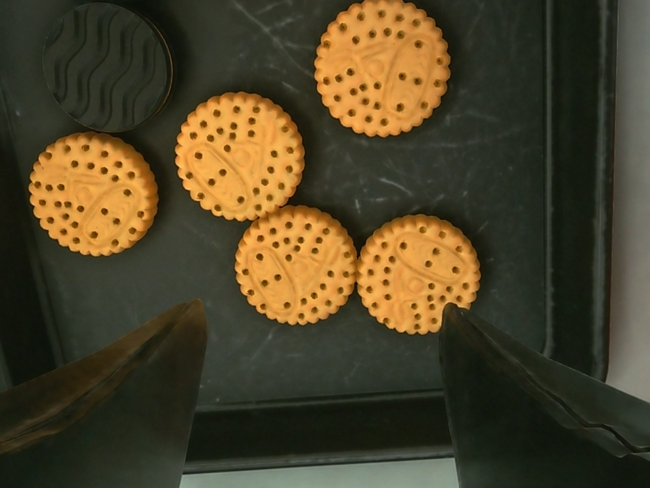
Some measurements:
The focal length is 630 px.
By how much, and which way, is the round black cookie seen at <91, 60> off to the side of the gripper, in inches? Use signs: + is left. 3.3
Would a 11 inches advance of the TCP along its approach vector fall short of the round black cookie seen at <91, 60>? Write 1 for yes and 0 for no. 0
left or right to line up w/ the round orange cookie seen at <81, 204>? left
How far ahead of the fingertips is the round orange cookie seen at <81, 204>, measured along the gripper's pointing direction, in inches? 3.8
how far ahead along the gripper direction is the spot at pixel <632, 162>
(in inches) 4.2
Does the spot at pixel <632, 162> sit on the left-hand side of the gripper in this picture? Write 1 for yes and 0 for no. 0
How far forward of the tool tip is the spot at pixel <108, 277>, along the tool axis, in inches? 3.5
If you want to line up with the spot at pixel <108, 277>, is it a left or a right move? left
